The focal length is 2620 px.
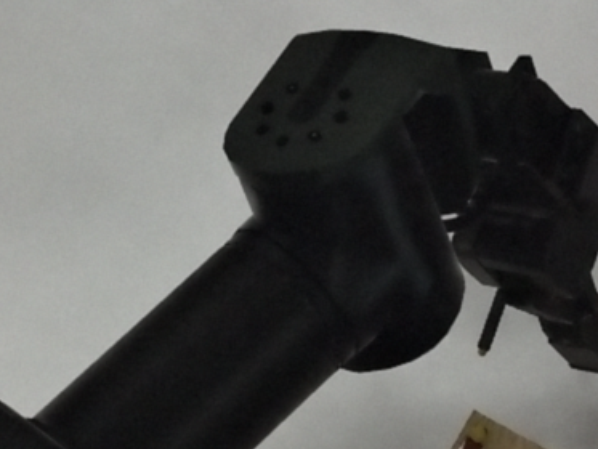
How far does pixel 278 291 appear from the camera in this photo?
1.118 m

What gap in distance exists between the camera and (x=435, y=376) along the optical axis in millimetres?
1480

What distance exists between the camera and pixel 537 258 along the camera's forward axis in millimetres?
1271

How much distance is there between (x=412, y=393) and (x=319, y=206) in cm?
38.1

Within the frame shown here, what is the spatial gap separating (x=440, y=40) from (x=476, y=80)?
0.346 metres

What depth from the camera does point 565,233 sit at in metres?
1.282

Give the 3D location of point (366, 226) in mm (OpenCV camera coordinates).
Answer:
(29, 1, 1127)

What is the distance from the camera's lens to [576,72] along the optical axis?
1.536 metres

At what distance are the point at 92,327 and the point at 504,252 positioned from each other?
11.85 inches

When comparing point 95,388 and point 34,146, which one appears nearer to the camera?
point 95,388

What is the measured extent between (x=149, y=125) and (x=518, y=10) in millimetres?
228

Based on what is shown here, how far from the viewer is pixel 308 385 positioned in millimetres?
1131

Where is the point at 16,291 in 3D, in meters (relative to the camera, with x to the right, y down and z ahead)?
(-0.161, 0.038, 1.491)

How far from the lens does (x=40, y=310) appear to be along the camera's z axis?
4.882ft

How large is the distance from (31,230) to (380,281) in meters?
0.409

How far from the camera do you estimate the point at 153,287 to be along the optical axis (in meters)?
1.493

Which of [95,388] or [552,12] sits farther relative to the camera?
[552,12]

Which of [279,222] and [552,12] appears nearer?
[279,222]

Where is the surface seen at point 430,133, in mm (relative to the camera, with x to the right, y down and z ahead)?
(59, -41, 1182)

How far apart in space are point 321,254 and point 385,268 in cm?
3.2

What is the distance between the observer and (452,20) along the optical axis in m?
1.545
